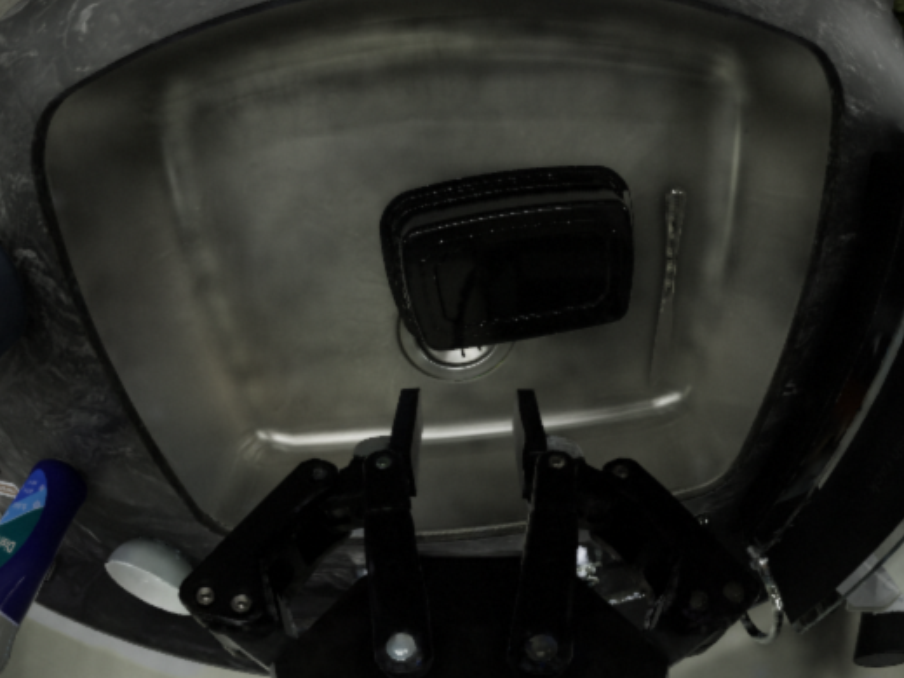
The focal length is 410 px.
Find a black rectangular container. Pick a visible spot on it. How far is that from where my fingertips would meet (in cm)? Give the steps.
Where the fingertips would meet: at (467, 408), depth ≈ 16.0 cm
Black rectangular container: at (539, 255), depth ≈ 30.8 cm
Ahead = object depth - fingertip depth = 30.8 - 16.0 = 14.8 cm
Right of the fingertips ≈ 5.7 cm
Down from the fingertips ≈ -9.2 cm
Total distance = sqrt(ahead^2 + right^2 + down^2) = sqrt(14.8^2 + 5.7^2 + (-9.2)^2) = 18.3 cm
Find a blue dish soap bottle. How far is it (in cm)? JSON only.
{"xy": [30, 513], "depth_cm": 20.3}
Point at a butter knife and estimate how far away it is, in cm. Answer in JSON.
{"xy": [678, 206], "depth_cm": 32.9}
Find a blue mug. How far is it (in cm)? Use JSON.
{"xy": [2, 325], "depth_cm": 15.4}
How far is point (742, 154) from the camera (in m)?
0.291
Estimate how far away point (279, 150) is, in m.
0.291
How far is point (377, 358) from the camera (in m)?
0.405
